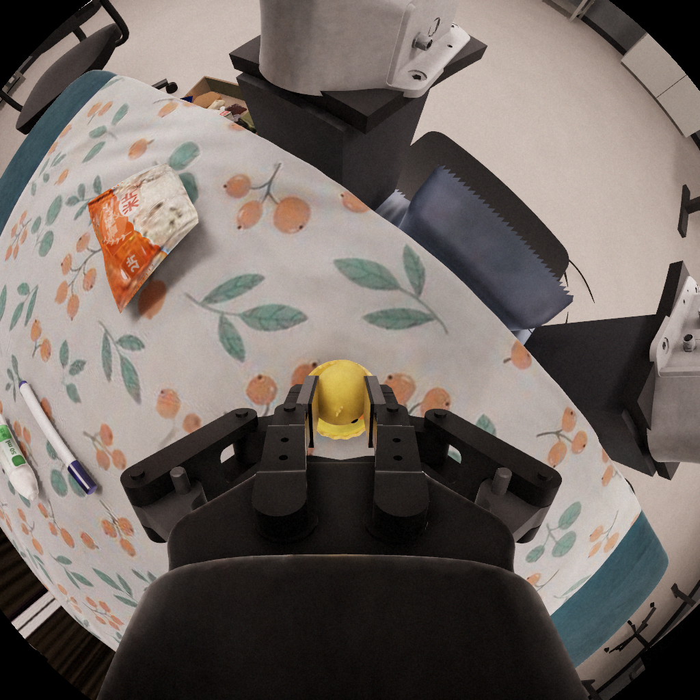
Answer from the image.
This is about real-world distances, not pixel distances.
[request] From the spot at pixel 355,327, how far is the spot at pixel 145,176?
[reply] Somewhere around 20.9 cm.
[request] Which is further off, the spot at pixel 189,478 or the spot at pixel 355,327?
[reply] Farther: the spot at pixel 355,327
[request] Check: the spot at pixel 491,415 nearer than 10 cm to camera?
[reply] no
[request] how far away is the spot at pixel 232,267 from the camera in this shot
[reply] It's 19.2 cm away.
